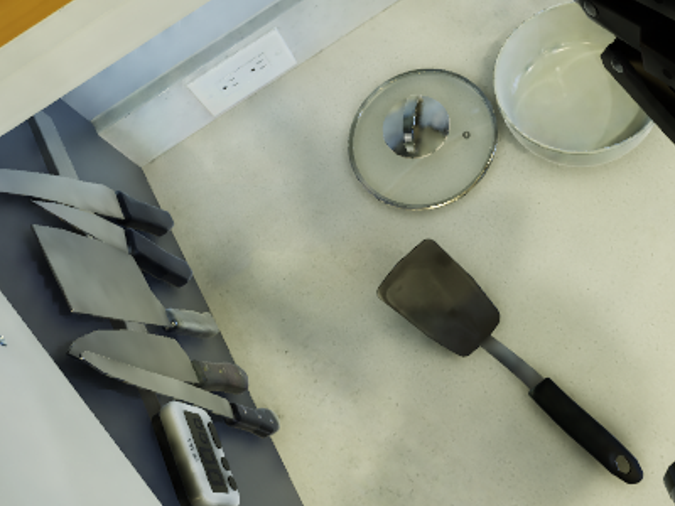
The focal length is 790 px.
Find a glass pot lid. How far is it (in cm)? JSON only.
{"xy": [439, 134], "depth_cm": 87.5}
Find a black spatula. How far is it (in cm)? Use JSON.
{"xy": [458, 299], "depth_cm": 80.6}
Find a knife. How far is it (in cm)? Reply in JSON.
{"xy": [122, 211], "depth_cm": 77.3}
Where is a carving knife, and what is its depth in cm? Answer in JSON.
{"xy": [115, 236], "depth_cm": 70.6}
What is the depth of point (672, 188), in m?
0.824
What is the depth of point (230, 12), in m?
0.880
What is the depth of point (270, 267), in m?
0.898
